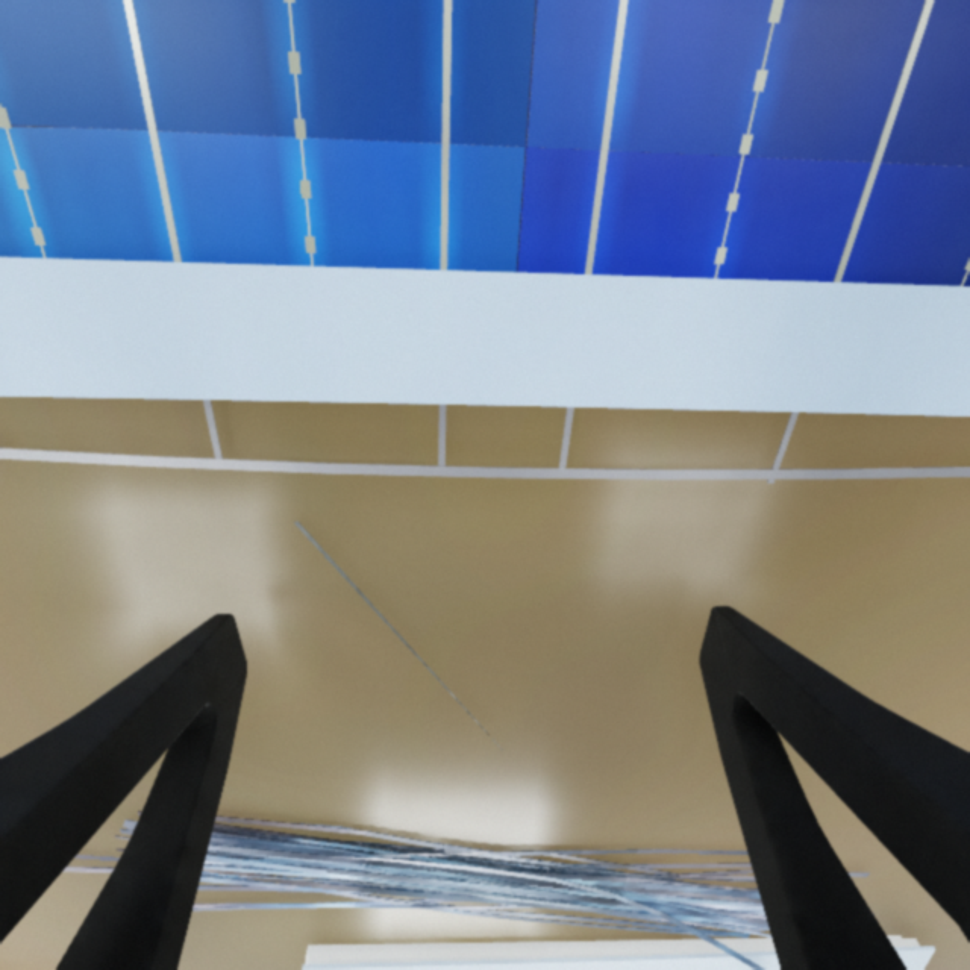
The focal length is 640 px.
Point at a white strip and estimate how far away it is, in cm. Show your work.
Position in the image: (567, 352)
Edges: (483, 404), (486, 271)
Apparent span = √((486 - 483)² + (404 - 271)²) = 133 px
Real span ≈ 2.0 cm
Distance from the camera = focal length · real span / apparent span = 640 · 2.0 / 133 = 9.6 cm
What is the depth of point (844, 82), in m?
0.078
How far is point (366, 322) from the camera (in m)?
0.091
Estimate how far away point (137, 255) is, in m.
0.086
